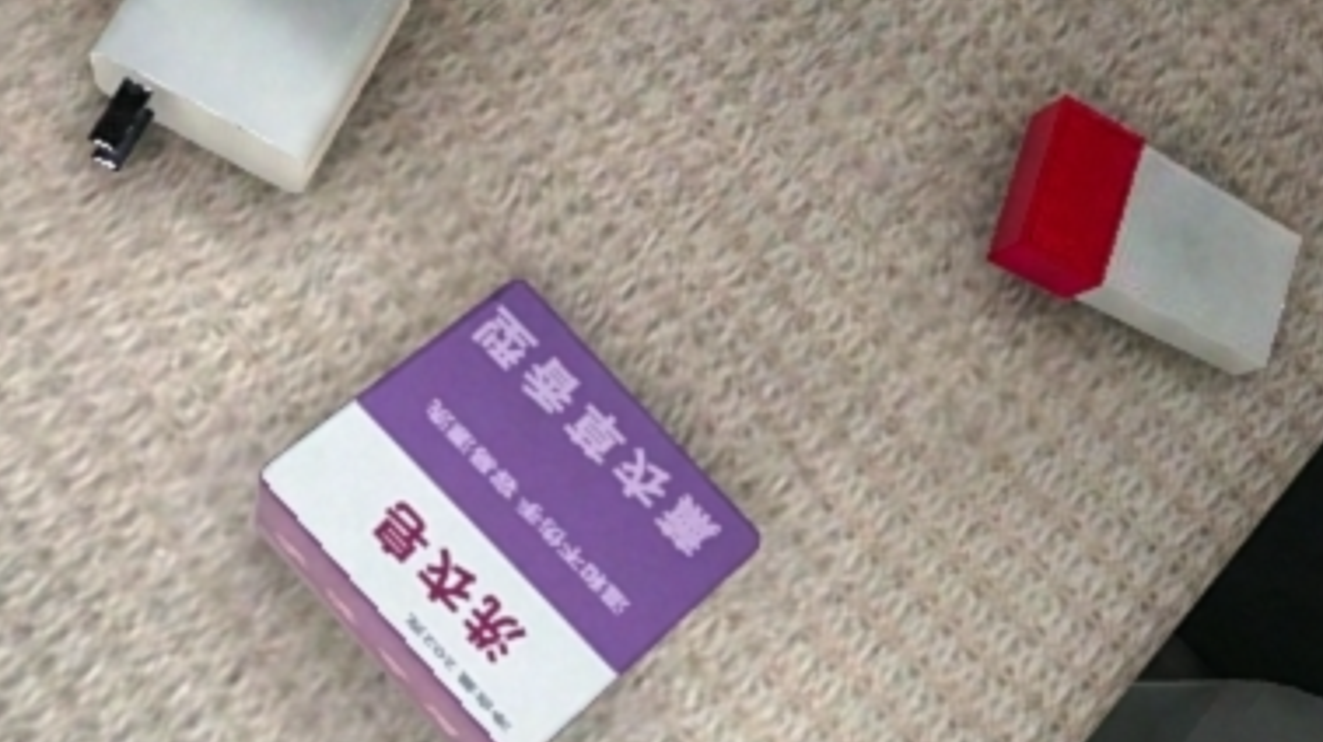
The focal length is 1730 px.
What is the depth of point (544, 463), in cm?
32.2
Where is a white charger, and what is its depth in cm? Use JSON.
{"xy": [246, 19], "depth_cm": 35.2}
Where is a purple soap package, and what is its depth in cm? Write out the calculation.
Location: (470, 481)
Edges: (370, 385), (631, 668)
Size in the image = √((631 − 370)² + (668 − 385)²) = 385 px
Physical size ≈ 7.0 cm
Distance = focal length × physical size ÷ size in the image = 1730 × 7.0 ÷ 385 = 31.5 cm
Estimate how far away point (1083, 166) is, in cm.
39.2
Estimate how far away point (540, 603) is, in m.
0.316
